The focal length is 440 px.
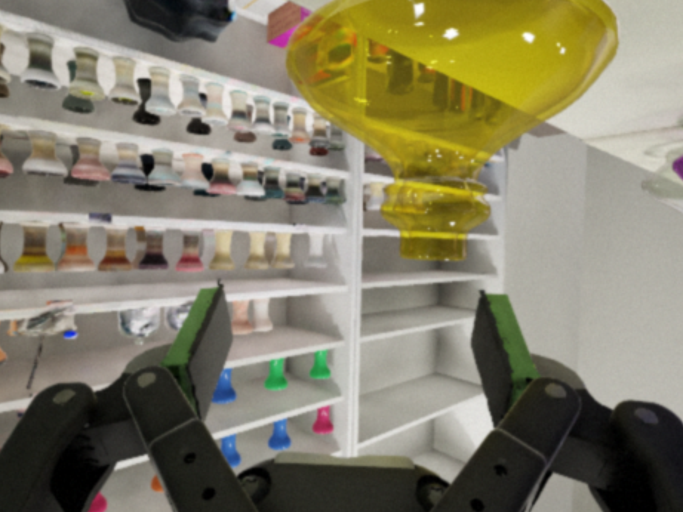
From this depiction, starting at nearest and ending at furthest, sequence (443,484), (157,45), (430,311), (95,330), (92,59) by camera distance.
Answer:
(443,484), (92,59), (95,330), (157,45), (430,311)

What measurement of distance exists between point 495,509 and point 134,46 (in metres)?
1.262

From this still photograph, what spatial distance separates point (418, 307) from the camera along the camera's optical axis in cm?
186.4

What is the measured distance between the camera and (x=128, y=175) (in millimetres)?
806

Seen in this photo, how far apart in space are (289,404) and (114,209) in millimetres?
654

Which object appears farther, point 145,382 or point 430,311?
point 430,311

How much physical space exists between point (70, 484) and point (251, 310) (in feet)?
4.067

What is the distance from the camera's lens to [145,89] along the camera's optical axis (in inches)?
36.21

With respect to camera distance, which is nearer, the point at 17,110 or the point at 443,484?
the point at 443,484

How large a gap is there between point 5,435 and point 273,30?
1.133 metres

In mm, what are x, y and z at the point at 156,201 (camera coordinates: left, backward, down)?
(476, -1126, -139)

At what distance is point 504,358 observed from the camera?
12.0 cm

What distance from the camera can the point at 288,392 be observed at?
48.25 inches

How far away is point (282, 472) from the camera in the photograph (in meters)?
0.092

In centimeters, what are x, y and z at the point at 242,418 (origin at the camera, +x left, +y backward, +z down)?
(23.6, -104.6, 38.6)

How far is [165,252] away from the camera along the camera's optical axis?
1146 millimetres

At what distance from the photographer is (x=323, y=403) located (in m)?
1.171
